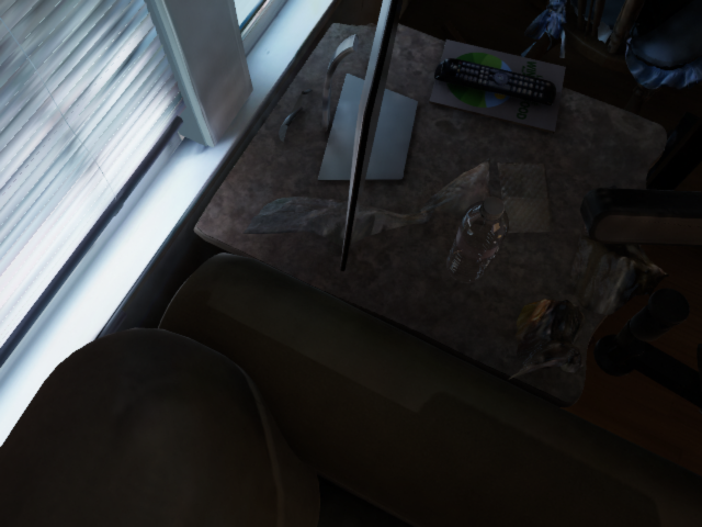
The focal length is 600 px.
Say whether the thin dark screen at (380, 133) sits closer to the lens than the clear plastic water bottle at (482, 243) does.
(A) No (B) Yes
(A) No
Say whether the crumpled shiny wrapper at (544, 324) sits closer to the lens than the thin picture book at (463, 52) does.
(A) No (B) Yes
(B) Yes
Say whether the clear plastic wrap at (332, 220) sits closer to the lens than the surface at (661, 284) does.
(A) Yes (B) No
(A) Yes
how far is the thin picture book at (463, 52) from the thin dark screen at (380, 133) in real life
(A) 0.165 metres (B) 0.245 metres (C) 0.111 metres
(B) 0.245 metres
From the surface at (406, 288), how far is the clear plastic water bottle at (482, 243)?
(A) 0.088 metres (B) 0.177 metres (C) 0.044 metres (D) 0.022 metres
(B) 0.177 metres
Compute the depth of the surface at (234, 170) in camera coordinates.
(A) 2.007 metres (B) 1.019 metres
(B) 1.019 metres
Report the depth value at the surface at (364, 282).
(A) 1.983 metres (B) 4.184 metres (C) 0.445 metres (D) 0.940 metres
(D) 0.940 metres
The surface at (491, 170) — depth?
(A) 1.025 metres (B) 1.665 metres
(A) 1.025 metres
